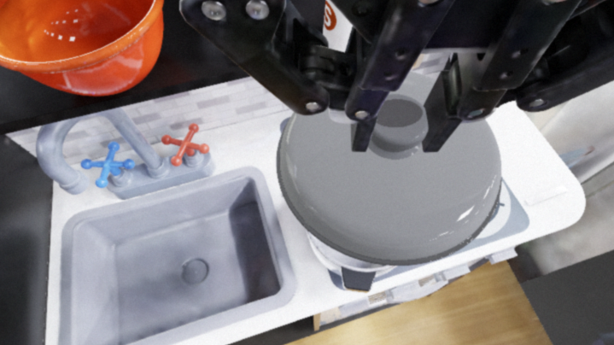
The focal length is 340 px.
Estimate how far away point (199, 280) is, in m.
0.457
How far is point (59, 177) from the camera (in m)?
0.300
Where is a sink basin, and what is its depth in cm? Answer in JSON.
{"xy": [110, 289], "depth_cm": 44.0}
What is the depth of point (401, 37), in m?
0.079
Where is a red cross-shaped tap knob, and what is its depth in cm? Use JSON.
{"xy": [204, 149], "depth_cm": 39.6}
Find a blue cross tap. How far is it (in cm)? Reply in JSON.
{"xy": [114, 168], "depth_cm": 39.6}
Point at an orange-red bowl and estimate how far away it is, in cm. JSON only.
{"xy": [68, 47], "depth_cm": 25.1}
